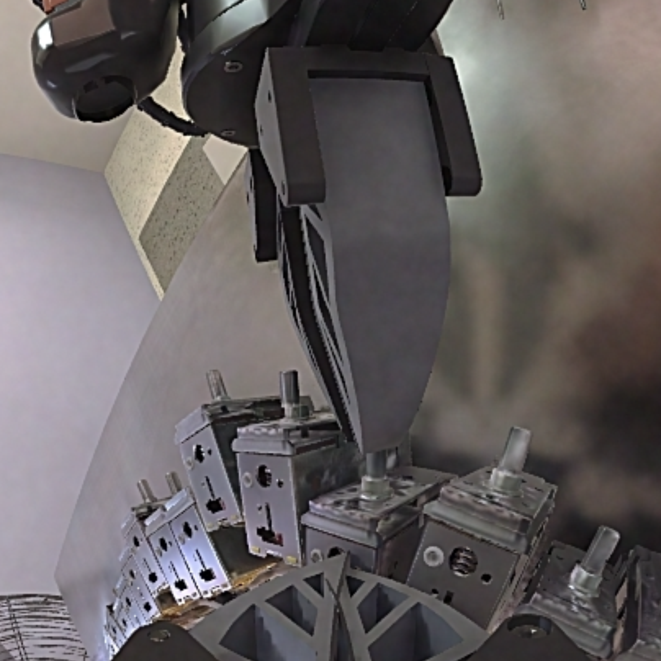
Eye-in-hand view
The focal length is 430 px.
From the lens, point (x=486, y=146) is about 14.7 cm away.
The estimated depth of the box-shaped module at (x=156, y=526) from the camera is 15.3 cm.
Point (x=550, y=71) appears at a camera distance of 13.1 cm.
